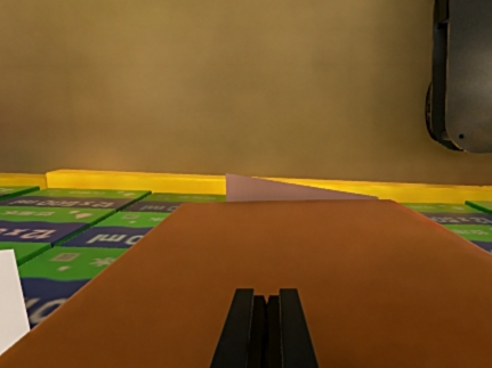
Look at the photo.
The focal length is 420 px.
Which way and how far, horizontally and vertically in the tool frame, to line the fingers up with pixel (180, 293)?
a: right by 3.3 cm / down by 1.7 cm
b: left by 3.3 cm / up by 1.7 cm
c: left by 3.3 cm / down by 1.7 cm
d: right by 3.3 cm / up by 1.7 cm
c
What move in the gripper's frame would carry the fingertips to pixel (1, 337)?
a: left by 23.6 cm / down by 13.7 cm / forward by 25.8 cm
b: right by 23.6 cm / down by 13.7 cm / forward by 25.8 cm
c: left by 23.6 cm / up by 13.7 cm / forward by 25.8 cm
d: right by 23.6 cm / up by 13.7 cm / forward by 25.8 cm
a
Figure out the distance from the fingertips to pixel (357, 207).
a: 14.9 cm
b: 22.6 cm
b
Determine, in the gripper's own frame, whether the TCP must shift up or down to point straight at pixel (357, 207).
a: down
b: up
a
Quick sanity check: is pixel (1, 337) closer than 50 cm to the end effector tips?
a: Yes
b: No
a
